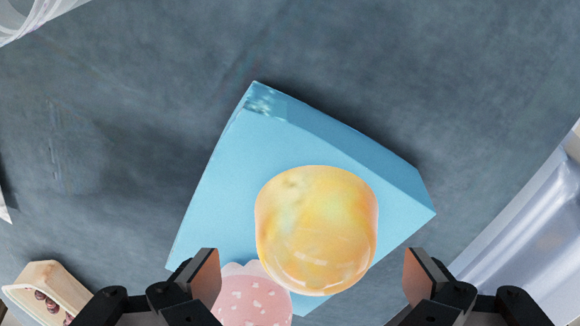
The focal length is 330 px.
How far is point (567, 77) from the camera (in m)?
0.17
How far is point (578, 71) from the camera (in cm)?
16.8
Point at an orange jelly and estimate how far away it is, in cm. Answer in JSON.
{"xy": [330, 256], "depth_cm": 15.7}
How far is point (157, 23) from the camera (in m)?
0.16
